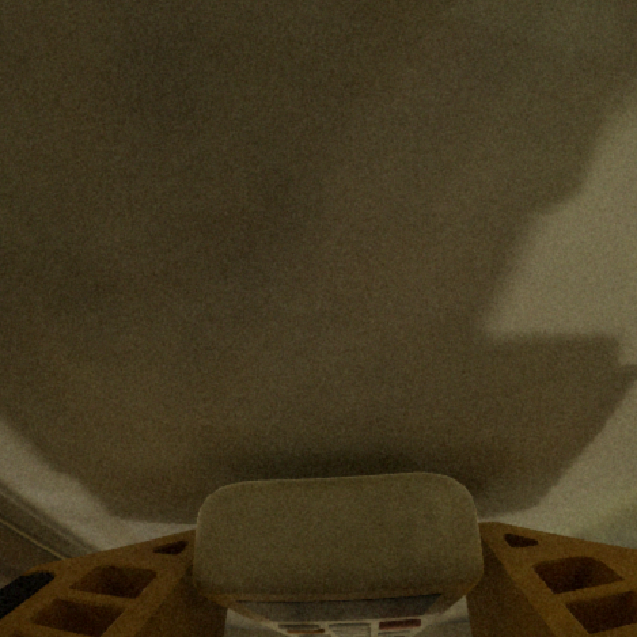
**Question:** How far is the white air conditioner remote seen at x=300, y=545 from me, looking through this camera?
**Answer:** 6.5 cm

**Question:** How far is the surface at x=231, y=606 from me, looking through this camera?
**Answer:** 7.5 cm

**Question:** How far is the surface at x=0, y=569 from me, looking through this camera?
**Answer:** 10.1 cm

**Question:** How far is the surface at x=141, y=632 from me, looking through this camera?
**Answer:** 5.1 cm

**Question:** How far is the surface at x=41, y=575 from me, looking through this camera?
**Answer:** 6.2 cm

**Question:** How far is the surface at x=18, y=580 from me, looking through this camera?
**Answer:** 5.9 cm

